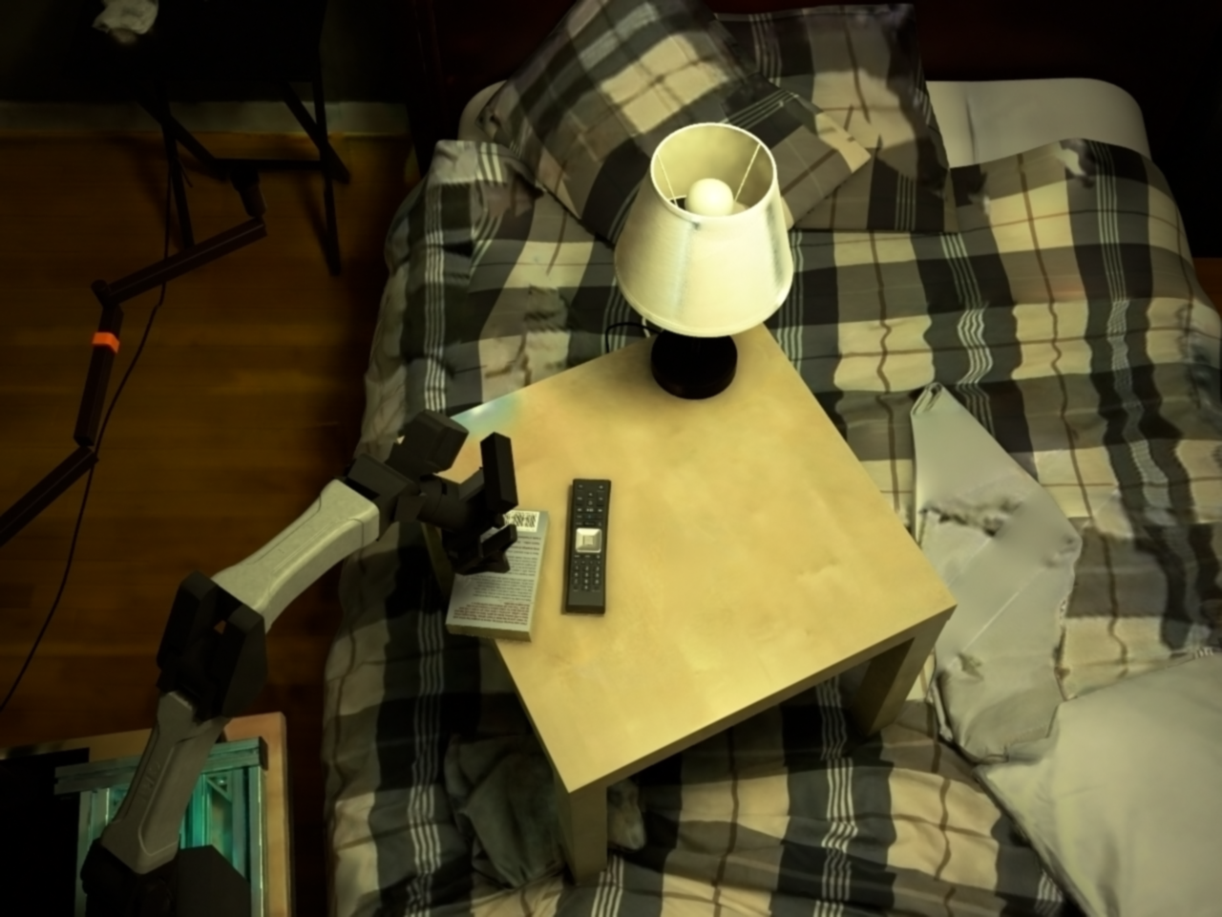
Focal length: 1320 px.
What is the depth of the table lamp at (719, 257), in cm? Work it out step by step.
Actual size ≈ 21.7 cm
Edge pixels: (614, 276), (789, 245)
Size in pixels = √((789 - 614)² + (276 - 245)²) = 178 px
Distance = focal length · actual size / size in pixels = 1320 · 21.7 / 178 = 160.9 cm
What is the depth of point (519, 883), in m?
1.865
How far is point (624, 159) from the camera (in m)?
2.413
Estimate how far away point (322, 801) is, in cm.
263.1
